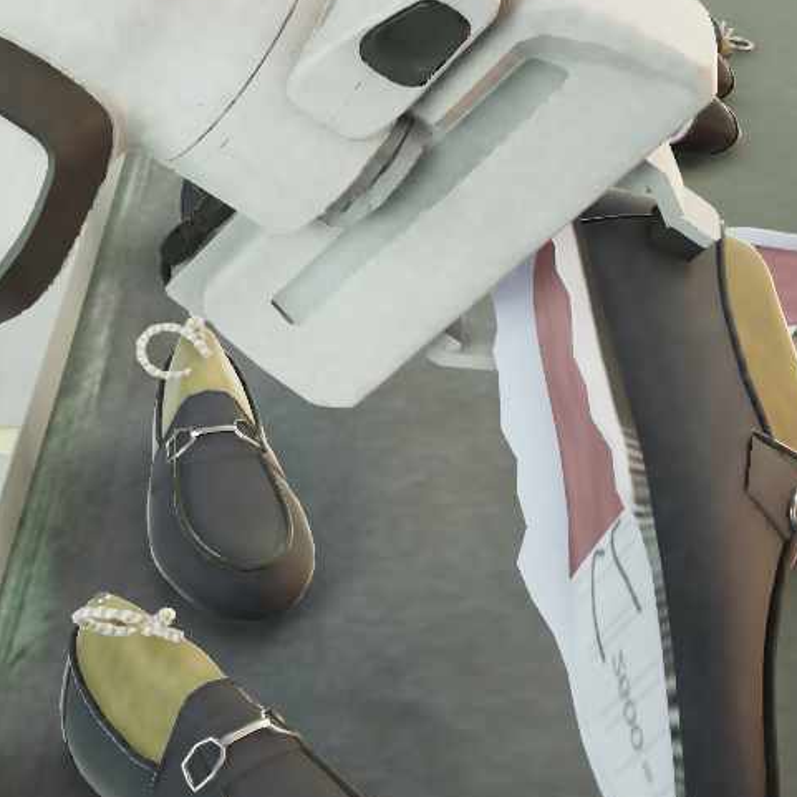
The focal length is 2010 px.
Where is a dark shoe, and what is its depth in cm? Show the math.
Pixel: (242, 560)
Edge pixels: (147, 499), (268, 447)
Size in the image = √((268 - 147)² + (499 - 447)²) = 132 px
True size ≈ 7.3 cm
Distance from the camera = focal length · true size / size in the image = 2010 · 7.3 / 132 = 111.2 cm
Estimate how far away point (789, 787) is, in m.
0.907
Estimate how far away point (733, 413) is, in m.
0.633
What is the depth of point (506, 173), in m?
0.640
